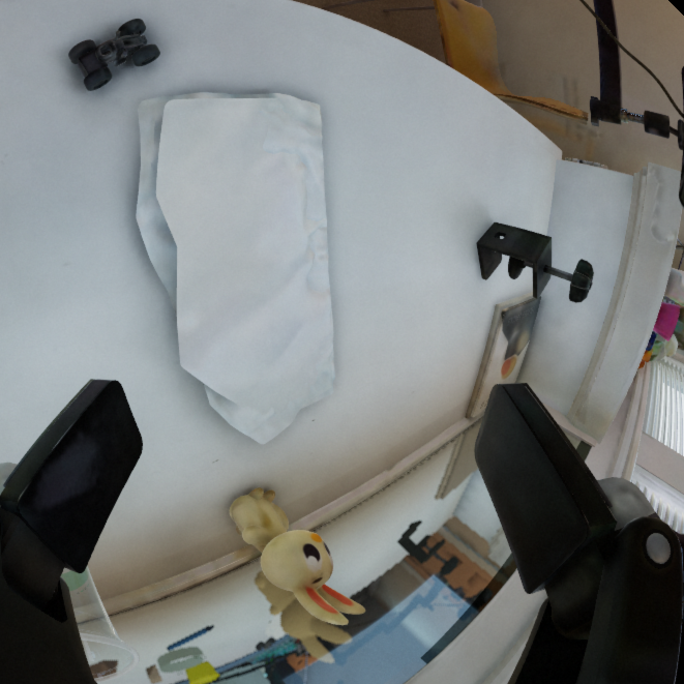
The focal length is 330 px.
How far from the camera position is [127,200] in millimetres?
126

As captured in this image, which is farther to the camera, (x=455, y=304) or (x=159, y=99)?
(x=455, y=304)

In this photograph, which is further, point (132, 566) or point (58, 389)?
point (132, 566)

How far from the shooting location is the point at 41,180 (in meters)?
0.094

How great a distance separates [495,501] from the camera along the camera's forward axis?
0.058 metres

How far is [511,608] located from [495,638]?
0.038m

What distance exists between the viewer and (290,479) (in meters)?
0.284

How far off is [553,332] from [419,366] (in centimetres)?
32.8

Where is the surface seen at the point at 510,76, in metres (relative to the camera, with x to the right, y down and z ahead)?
(0.878, -1.360, 1.170)

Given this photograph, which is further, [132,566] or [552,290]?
[552,290]

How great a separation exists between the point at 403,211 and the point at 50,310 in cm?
24.3

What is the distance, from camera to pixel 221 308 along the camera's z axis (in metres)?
0.166

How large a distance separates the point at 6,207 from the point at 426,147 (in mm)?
280

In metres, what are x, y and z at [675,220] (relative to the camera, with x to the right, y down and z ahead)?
(0.460, -0.167, 0.272)

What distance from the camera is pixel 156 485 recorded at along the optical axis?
196 millimetres

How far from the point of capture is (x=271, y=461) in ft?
0.850

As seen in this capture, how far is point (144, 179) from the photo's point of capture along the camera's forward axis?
4.83 inches

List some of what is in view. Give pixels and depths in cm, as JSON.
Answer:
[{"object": "small black wheeled toy", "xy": [86, 61], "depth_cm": 7.4}, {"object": "yellow bunny toy", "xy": [264, 526], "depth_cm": 23.0}, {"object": "white wrinkled sheet", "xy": [247, 309], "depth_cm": 17.8}, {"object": "orange-yellow chair", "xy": [464, 28], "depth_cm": 66.2}, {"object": "black clamp", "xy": [529, 249], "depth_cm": 28.9}]
